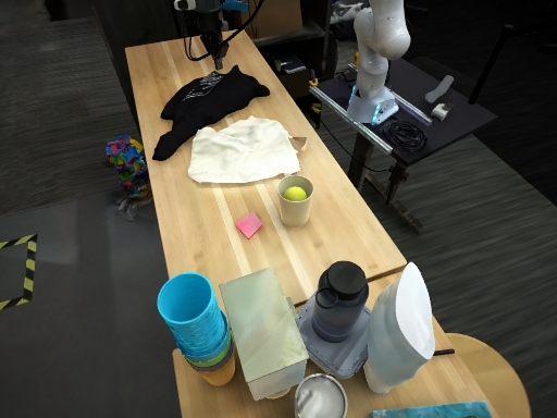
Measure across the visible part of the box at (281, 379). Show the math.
Physical size ≈ 9.8 cm
Edges: (251, 392), (304, 371)
Apparent size = √((304 − 251)² + (392 − 371)²) = 57 px
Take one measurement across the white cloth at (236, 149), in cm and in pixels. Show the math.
Physical size ≈ 38.4 cm
Edges: (192, 149), (306, 149)
Apparent size = 306 − 192 = 114 px
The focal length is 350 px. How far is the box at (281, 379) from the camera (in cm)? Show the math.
Depth = focal length × physical size ÷ apparent size = 350 × 9.8 ÷ 57 = 60.2 cm
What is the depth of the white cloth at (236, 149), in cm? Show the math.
Depth = focal length × physical size ÷ apparent size = 350 × 38.4 ÷ 114 = 117.9 cm
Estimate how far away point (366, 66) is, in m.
1.280
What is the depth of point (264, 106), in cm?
136.4
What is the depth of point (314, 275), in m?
0.888
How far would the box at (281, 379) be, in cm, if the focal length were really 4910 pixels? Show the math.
Depth = focal length × physical size ÷ apparent size = 4910 × 9.8 ÷ 57 = 844.2 cm
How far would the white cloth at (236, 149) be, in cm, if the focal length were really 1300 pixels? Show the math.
Depth = focal length × physical size ÷ apparent size = 1300 × 38.4 ÷ 114 = 437.9 cm
